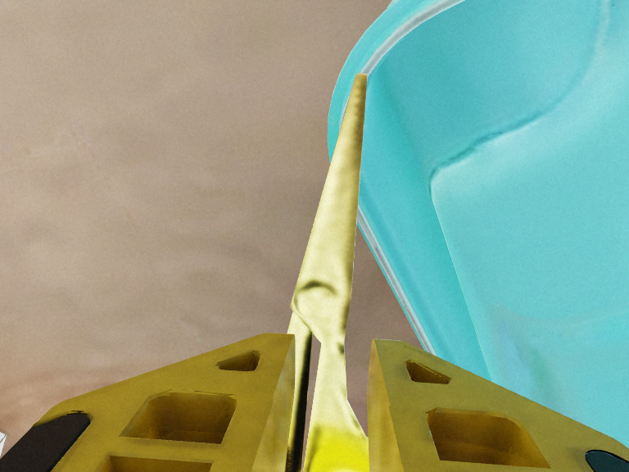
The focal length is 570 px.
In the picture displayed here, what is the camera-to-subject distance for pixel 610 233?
6.36 inches

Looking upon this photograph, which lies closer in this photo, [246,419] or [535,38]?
[246,419]

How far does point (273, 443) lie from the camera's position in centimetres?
7.2

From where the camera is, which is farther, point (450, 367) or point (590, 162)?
point (590, 162)

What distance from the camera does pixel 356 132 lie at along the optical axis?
74 millimetres

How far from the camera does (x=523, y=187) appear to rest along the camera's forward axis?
158 millimetres

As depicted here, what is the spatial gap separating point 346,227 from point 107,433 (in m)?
0.040

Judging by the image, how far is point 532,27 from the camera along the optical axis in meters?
0.136

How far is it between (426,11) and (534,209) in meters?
0.098

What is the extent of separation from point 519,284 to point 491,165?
4.1 centimetres

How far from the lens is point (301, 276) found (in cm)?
8.6

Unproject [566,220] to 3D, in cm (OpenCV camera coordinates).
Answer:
(6.9, -0.4, 16.1)

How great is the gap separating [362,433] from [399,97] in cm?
8.6

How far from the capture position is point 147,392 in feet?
0.229

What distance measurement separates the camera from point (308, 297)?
8.6 cm

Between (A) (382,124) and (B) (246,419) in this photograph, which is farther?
(A) (382,124)

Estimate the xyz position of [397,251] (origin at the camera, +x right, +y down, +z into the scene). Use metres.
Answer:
(0.015, 0.003, 0.106)
